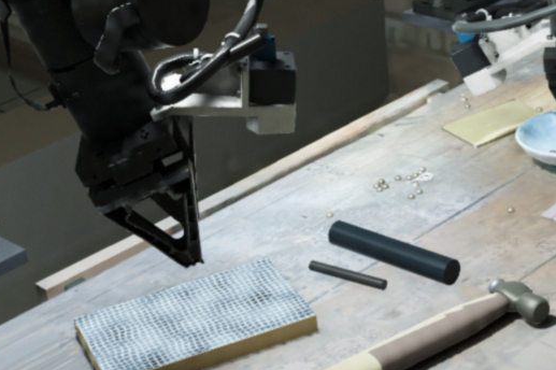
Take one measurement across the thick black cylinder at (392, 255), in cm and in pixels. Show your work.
Real size ≈ 2.0 cm
Edge pixels: (390, 264), (398, 240)
Size in pixels = √((398 − 390)² + (264 − 240)²) = 25 px
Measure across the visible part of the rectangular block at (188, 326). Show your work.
Real size ≈ 16.3 cm
Edge pixels: (90, 359), (295, 291)
Size in pixels = √((295 − 90)² + (359 − 291)²) = 216 px
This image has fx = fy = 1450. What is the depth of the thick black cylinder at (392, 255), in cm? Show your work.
Distance = focal length × real size / size in pixels = 1450 × 2.0 / 25 = 116.0 cm
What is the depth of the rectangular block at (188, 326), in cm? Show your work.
Distance = focal length × real size / size in pixels = 1450 × 16.3 / 216 = 109.4 cm
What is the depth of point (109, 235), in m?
2.40
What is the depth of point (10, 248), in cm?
123.7
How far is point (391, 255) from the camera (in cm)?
114.0
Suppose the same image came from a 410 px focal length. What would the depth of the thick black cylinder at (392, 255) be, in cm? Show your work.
Distance = focal length × real size / size in pixels = 410 × 2.0 / 25 = 32.8 cm
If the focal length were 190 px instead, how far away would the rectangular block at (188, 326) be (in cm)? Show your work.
Distance = focal length × real size / size in pixels = 190 × 16.3 / 216 = 14.3 cm
